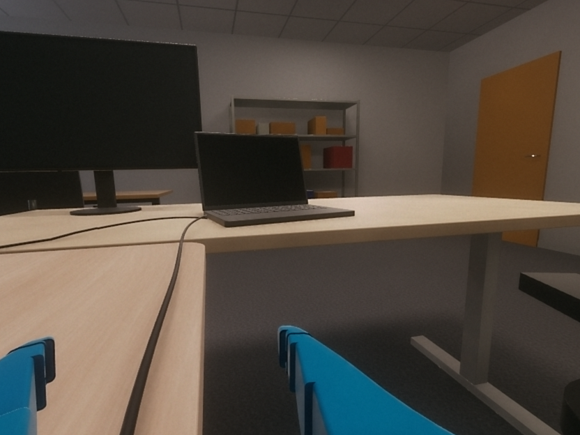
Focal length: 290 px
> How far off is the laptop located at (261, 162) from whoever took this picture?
0.847m
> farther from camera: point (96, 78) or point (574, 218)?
Point (96, 78)
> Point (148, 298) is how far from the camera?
0.228m
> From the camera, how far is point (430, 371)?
1.279m
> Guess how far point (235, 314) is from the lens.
1.807m
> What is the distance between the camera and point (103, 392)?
0.124m
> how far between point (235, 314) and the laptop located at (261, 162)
1.256m
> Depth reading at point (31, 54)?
0.777m
